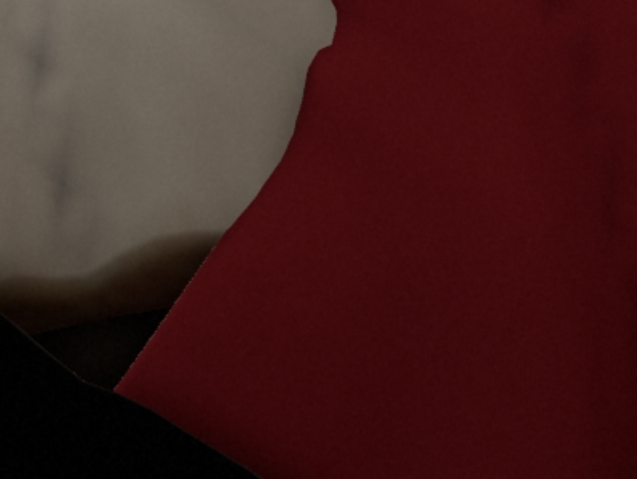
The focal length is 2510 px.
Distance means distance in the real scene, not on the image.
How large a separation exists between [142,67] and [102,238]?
0.026 metres

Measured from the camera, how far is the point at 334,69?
37.9 cm

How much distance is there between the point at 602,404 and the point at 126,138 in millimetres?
80

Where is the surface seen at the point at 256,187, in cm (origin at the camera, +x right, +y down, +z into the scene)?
(-0.9, -0.8, 37.2)

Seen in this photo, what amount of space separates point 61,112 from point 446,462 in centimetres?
7.8

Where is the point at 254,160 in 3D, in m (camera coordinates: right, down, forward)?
(-0.009, -0.012, 0.373)

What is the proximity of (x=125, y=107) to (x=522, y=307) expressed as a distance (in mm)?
66

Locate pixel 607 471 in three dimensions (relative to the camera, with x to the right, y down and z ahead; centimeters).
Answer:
(4.1, 3.3, 35.9)

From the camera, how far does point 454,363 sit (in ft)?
1.191

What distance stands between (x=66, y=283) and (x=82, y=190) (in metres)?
0.014

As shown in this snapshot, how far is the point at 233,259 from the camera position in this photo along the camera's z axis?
0.367 metres

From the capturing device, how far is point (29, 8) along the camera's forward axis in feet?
1.256

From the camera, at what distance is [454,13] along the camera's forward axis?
0.381m

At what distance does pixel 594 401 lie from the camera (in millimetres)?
361

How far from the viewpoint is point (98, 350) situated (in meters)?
0.380

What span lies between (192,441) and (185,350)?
0.016 m

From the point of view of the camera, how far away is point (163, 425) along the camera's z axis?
35.1 cm

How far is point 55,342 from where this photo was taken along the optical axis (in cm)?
38.0
